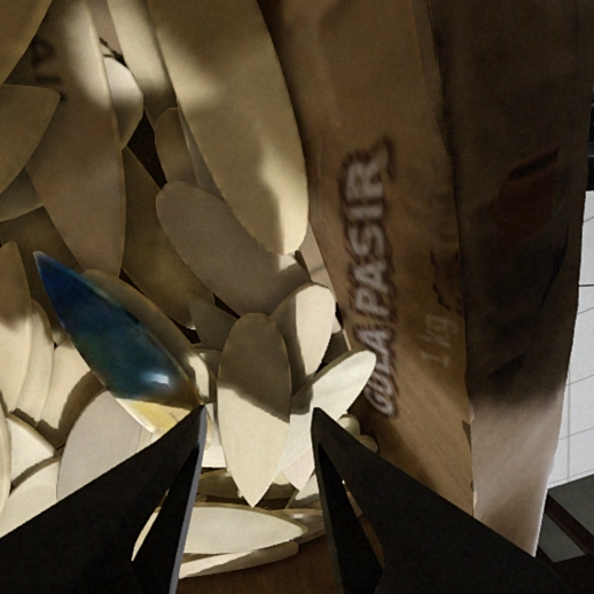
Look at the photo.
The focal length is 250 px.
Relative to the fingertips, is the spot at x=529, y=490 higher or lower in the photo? Lower.
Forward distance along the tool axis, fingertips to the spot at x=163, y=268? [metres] 0.024 metres.
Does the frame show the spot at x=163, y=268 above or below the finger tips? Above.
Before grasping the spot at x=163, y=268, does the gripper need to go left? Yes.
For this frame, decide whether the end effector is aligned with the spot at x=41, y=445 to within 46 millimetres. No.
